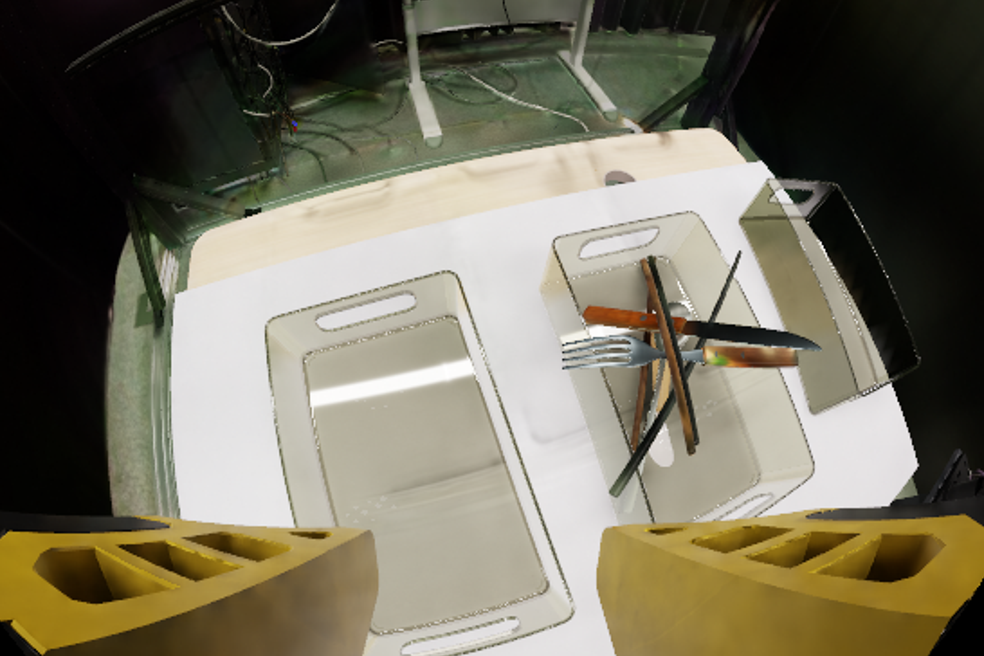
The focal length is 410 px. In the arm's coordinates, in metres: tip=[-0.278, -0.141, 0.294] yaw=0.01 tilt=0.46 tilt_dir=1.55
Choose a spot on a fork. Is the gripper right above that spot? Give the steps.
Fork: at (747, 361)
Going straight down, the gripper lands at: (475, 506)
Offset right in the picture ≈ 0.199 m
Offset up in the picture ≈ 0.085 m
Picture right, in the arm's axes = (cos(yaw), sin(yaw)) = (cos(0.01), sin(0.01)) = (1.000, 0.010)
Picture up, in the arm's axes = (-sin(yaw), cos(yaw)) = (-0.010, 1.000)
Move = offset right × picture right + offset up × picture up = 0.199 × (1.000, 0.010) + 0.085 × (-0.010, 1.000) = (0.198, 0.087) m
Goal = tip + move = (-0.278, -0.141) + (0.198, 0.087) = (-0.080, -0.054) m
Length of the move = √(0.198² + 0.087²) = 0.216 m
Lined up (within 0.02 m)? 0.216 ≥ 0.02, so no
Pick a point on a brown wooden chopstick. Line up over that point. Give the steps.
Brown wooden chopstick: at (676, 381)
Going straight down, the gripper lands at: (475, 506)
Offset right in the picture ≈ 0.121 m
Offset up in the picture ≈ 0.069 m
Picture right, in the arm's axes = (cos(yaw), sin(yaw)) = (cos(0.01), sin(0.01)) = (1.000, 0.010)
Picture up, in the arm's axes = (-sin(yaw), cos(yaw)) = (-0.010, 1.000)
Move = offset right × picture right + offset up × picture up = 0.121 × (1.000, 0.010) + 0.069 × (-0.010, 1.000) = (0.120, 0.070) m
Goal = tip + move = (-0.278, -0.141) + (0.120, 0.070) = (-0.158, -0.071) m
Length of the move = √(0.120² + 0.070²) = 0.139 m
Lined up before moving (within 0.02 m)? 0.139 ≥ 0.02, so no
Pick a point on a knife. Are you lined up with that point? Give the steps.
Knife: at (685, 328)
Going straight down, the gripper lands at: (475, 506)
Offset right in the picture ≈ 0.159 m
Offset up in the picture ≈ 0.119 m
Picture right, in the arm's axes = (cos(yaw), sin(yaw)) = (cos(0.01), sin(0.01)) = (1.000, 0.010)
Picture up, in the arm's axes = (-sin(yaw), cos(yaw)) = (-0.010, 1.000)
Move = offset right × picture right + offset up × picture up = 0.159 × (1.000, 0.010) + 0.119 × (-0.010, 1.000) = (0.158, 0.121) m
Goal = tip + move = (-0.278, -0.141) + (0.158, 0.121) = (-0.120, -0.020) m
Length of the move = √(0.158² + 0.121²) = 0.199 m
Lined up (within 0.02 m)? 0.199 ≥ 0.02, so no
